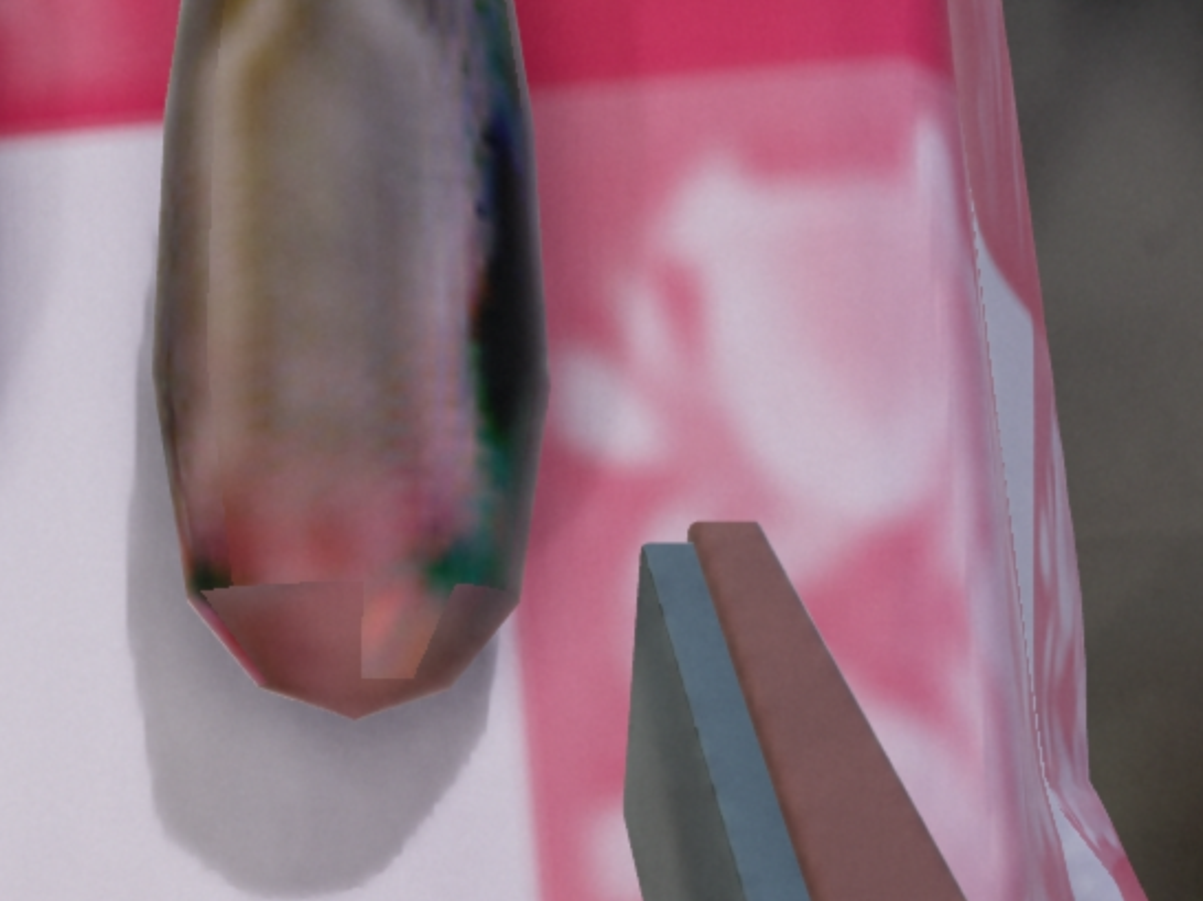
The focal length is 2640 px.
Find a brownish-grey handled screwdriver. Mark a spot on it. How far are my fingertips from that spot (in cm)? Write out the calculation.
Where the fingertips would meet: pixel (254, 662), depth ≈ 16.4 cm
Brownish-grey handled screwdriver: pixel (309, 181), depth ≈ 21.8 cm
Ahead = object depth - fingertip depth = 21.8 - 16.4 = 5.4 cm
Right of the fingertips ≈ 0.4 cm
Down from the fingertips ≈ -3.6 cm
Total distance = √(ahead² + right² + down²) = √(5.4² + 0.4² + (-3.6)²) = 6.5 cm
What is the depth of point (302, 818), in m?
0.247
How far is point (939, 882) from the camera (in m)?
0.123
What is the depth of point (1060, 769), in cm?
38.5
